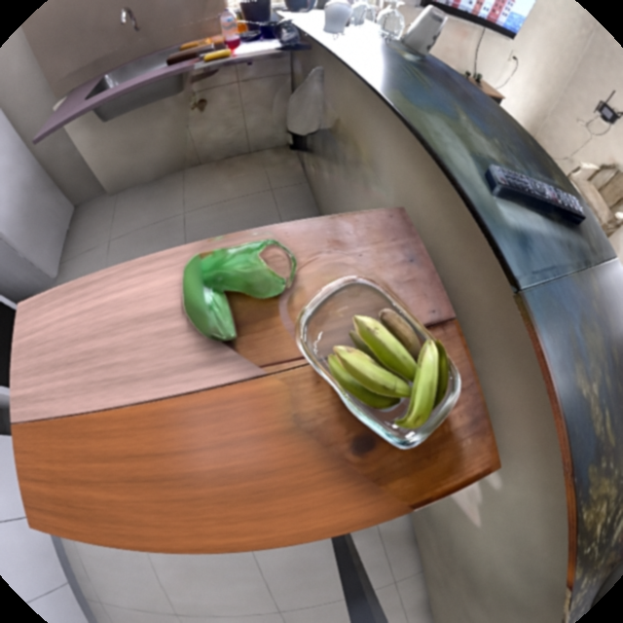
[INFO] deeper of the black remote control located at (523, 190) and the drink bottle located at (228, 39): drink bottle
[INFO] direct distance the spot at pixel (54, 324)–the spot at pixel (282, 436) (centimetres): 58.5
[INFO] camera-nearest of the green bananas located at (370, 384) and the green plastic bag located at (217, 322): green bananas
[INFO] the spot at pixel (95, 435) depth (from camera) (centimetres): 38.8
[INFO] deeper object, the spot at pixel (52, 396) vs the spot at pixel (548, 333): spot at pixel (52, 396)
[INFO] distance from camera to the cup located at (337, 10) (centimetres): 42.1
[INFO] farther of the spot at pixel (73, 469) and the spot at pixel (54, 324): spot at pixel (54, 324)
